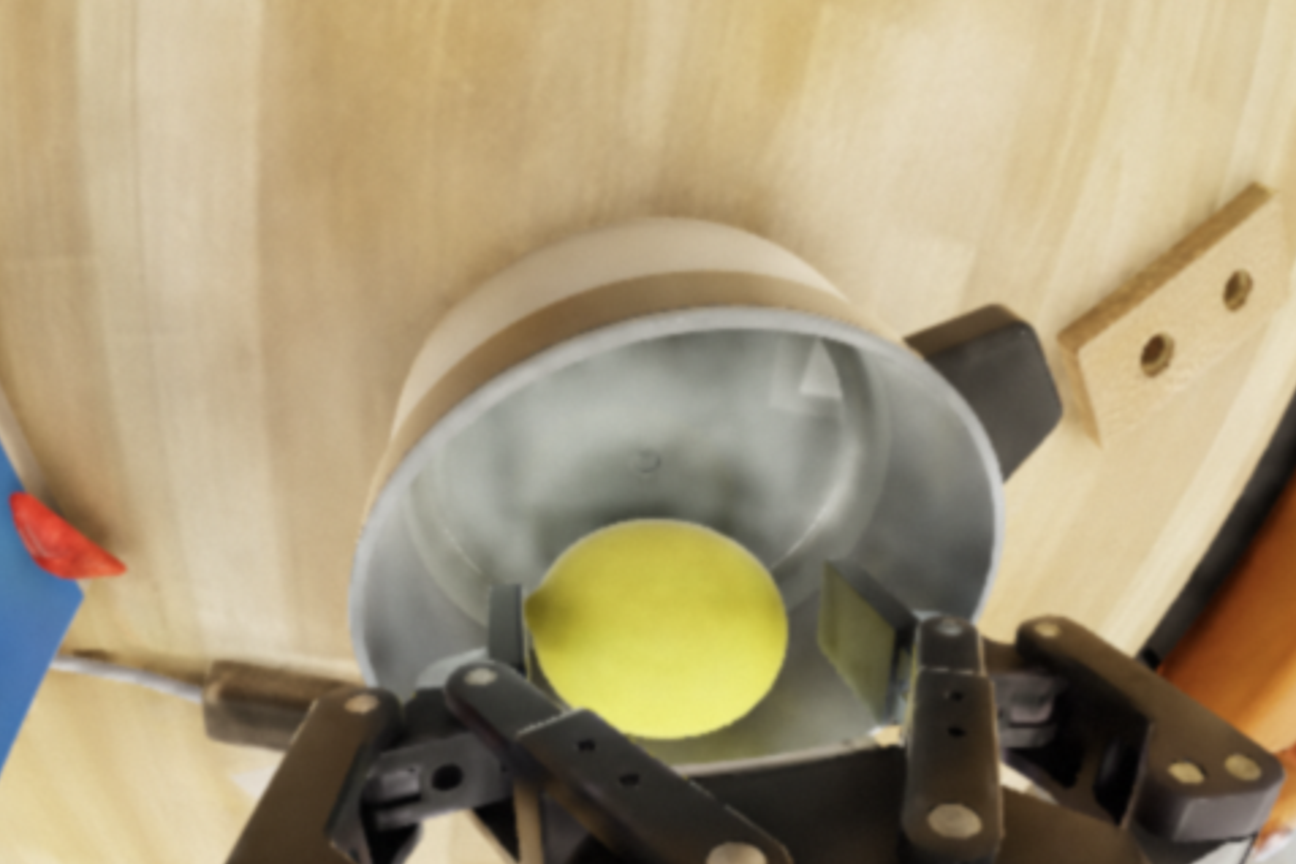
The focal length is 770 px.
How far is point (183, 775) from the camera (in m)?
0.26
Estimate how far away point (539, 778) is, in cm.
9.2
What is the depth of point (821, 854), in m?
0.08
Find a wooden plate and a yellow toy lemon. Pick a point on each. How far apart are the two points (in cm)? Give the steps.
Wooden plate: at (1243, 248), depth: about 14.2 cm
Yellow toy lemon: at (699, 650), depth: about 15.4 cm
Difference in the image plane: about 18.9 cm
Depth difference = 15.4 - 14.2 = 1.2 cm
Total distance = sqrt(difference in the image plane^2 + depth difference^2) = sqrt(18.9^2 + 1.2^2) = 18.9 cm
